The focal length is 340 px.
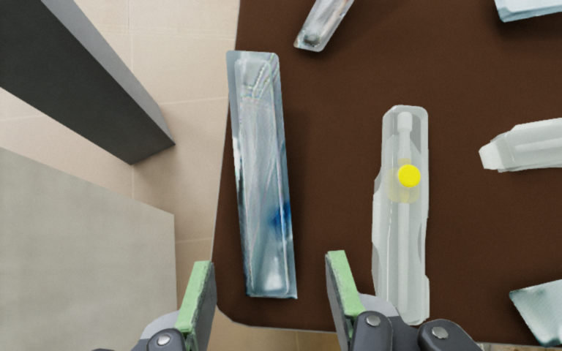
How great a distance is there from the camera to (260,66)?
162 millimetres

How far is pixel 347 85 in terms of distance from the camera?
206 millimetres

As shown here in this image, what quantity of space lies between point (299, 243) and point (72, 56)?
507mm

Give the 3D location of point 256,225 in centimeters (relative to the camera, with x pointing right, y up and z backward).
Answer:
(-1.2, -2.5, -16.8)

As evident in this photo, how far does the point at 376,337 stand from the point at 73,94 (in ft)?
2.111

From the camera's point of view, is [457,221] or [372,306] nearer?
[372,306]

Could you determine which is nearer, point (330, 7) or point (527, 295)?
point (527, 295)

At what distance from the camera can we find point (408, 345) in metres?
0.104

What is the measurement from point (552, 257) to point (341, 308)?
0.142 meters

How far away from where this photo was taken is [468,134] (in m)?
0.199

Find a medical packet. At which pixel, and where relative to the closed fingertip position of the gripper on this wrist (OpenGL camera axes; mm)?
[268,180], offset (-1, 42, -10)

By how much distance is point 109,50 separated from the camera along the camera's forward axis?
0.665 metres

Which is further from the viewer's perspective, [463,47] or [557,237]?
[463,47]

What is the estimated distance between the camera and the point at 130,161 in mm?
910

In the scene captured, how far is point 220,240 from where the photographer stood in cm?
18.4

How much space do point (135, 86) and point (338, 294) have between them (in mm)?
765

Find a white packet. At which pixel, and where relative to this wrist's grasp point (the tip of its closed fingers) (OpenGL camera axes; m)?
[409, 294], offset (0.070, -0.015, -0.014)

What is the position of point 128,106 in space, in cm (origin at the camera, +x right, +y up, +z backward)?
(-30.9, 14.0, -68.3)

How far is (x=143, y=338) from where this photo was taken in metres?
0.115
